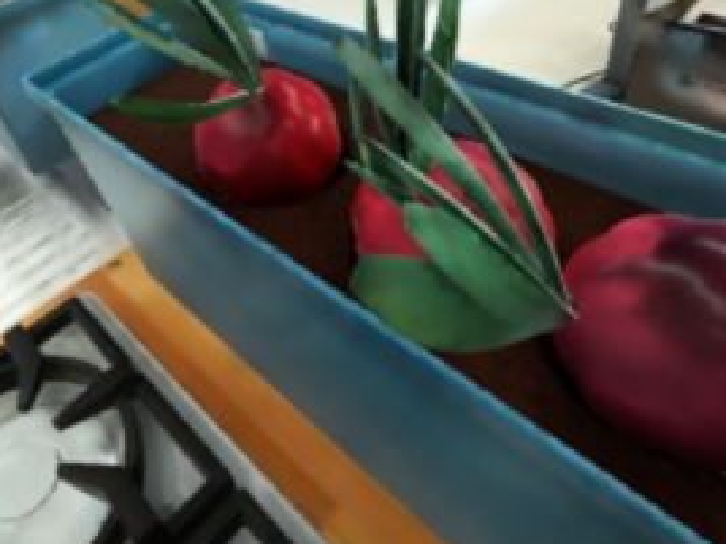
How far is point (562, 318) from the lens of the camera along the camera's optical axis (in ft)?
0.349

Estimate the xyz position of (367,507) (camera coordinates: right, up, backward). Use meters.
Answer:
(-0.004, -0.089, -0.276)

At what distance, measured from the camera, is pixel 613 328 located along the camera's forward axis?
134mm

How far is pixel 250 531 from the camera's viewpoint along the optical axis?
0.831ft

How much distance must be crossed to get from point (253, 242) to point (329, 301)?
2.4 centimetres

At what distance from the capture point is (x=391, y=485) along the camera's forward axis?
221mm

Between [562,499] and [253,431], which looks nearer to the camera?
[562,499]

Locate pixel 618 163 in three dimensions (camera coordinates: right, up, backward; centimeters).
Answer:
(6.7, 3.3, -17.6)

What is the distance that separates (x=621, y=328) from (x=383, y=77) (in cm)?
7.4

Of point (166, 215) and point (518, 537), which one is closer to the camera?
point (518, 537)

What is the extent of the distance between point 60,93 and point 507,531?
8.00 inches

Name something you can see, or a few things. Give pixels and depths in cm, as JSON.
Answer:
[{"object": "radish", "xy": [264, 125], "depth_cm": 17.3}]

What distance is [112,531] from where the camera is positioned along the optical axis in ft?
0.783

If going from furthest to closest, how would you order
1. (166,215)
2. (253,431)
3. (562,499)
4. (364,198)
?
1. (253,431)
2. (166,215)
3. (364,198)
4. (562,499)

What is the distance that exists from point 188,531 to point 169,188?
0.148 metres

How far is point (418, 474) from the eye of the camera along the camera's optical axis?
0.190 meters

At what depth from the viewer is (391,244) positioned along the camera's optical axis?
148mm

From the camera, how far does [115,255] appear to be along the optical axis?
0.365 meters
